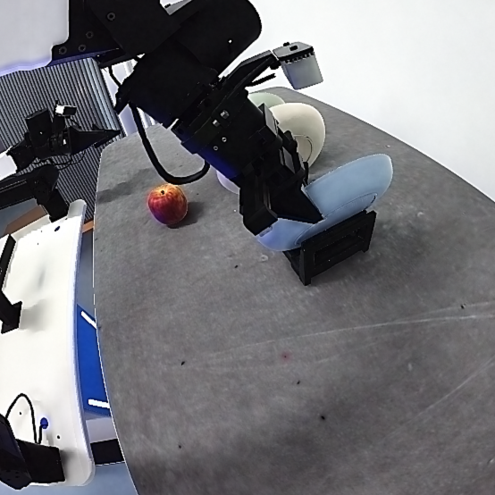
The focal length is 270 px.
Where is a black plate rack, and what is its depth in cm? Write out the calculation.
Position in the image: (321, 250)
Endpoints: (293, 269), (373, 228)
Span in the image = √((373 - 293)² + (269 - 228)²) = 90 px
Physical span ≈ 12.7 cm
Distance from the camera = focal length × physical span / span in the image = 270 × 12.7 / 90 = 38.1 cm
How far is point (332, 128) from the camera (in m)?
0.688
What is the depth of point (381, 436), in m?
0.203
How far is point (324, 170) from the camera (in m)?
0.549
